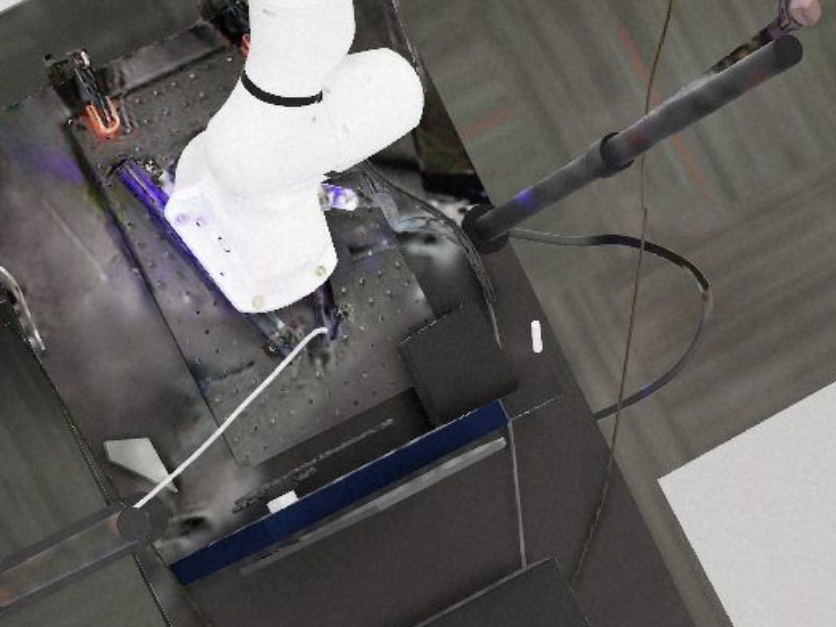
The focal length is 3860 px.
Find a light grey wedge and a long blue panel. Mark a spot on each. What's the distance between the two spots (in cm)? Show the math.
Light grey wedge: at (118, 450), depth ≈ 450.1 cm
Long blue panel: at (394, 466), depth ≈ 444.3 cm
Offset across the image ≈ 32.5 cm
Depth offset = 450.1 - 444.3 = 5.8 cm
Total distance = √(offset across the image² + depth offset²) = √(32.5² + 5.8²) = 33.0 cm
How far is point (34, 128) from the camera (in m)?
4.516
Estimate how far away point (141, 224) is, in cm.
454.1
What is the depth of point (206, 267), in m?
4.520
